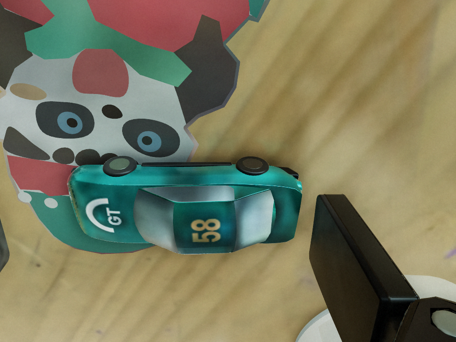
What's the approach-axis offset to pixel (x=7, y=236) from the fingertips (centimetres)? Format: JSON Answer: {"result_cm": 1.3}
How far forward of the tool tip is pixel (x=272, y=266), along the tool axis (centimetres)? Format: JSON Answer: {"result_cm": 1.4}
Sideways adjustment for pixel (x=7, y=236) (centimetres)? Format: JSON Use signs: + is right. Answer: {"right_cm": -6.0}
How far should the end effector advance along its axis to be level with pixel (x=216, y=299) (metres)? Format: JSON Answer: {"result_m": 0.018}
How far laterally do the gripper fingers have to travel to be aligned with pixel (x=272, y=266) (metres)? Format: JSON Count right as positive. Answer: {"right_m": 0.039}
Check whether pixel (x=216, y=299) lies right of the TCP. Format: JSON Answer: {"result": true}
